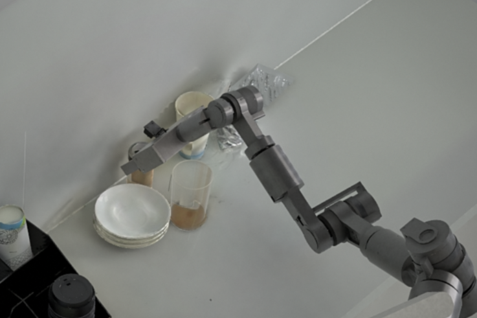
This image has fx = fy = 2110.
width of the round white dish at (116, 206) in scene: 0.16m
